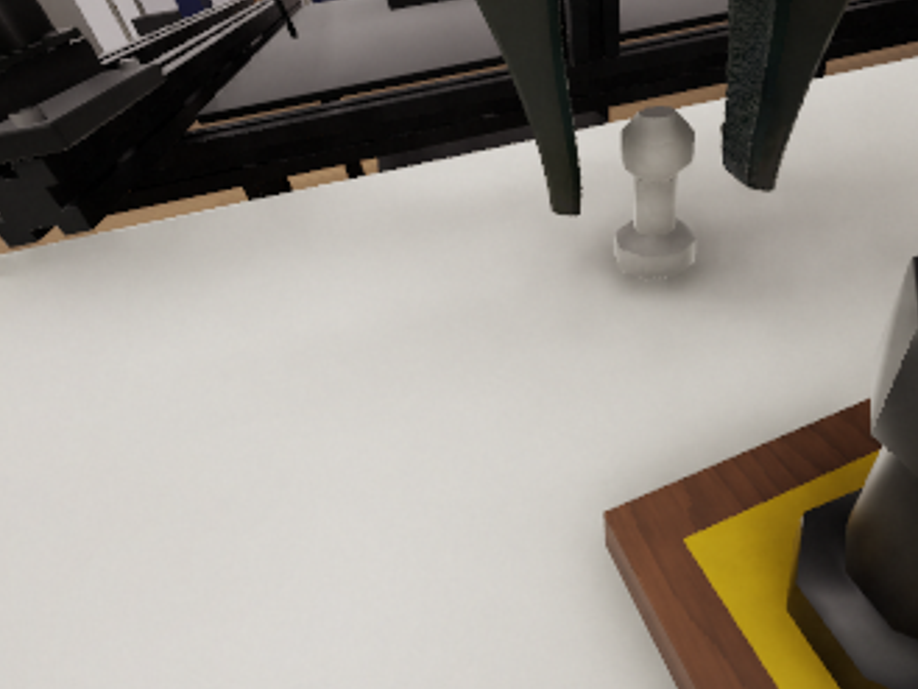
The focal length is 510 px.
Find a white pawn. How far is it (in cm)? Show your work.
Location: (645, 138)
Edges: (654, 106), (654, 278)
Apparent size = 278 - 106 = 172 px
Physical size ≈ 4.2 cm
Distance = focal length × physical size / apparent size = 510 × 4.2 / 172 = 12.5 cm
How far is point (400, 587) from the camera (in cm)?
7.8
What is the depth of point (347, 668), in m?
0.071
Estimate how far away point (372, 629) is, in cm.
7.4
